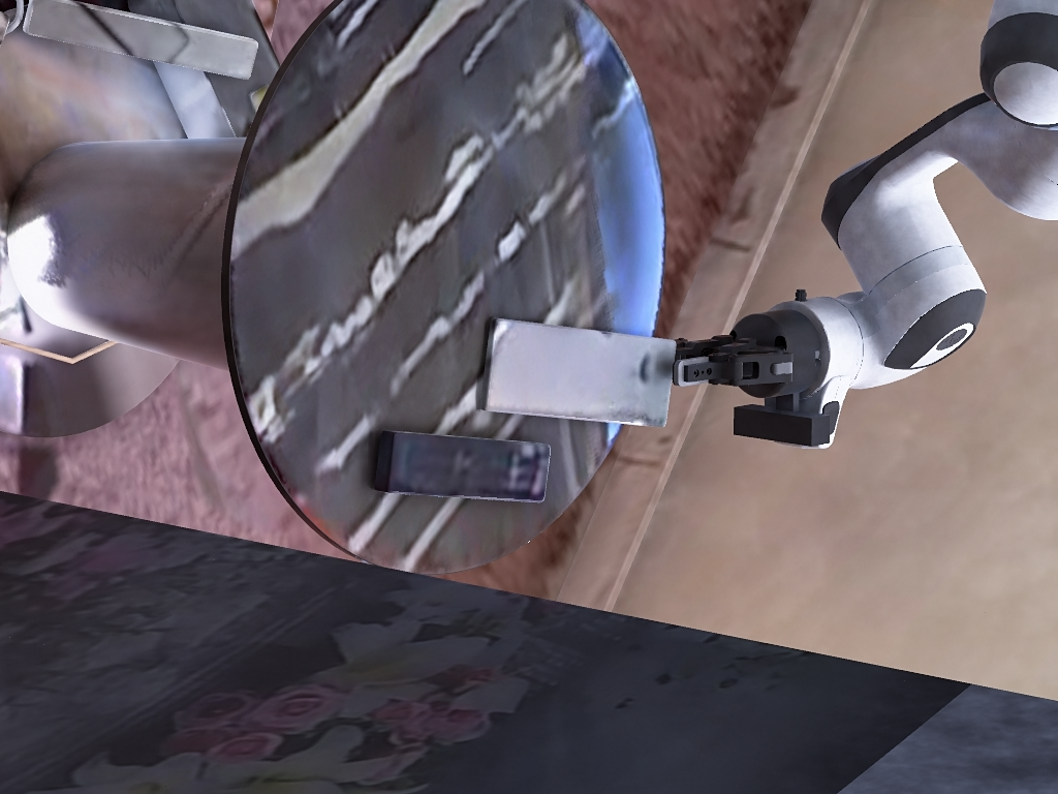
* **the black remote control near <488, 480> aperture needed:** 0.05 meters.
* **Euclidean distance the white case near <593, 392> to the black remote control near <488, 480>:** 0.15 meters.
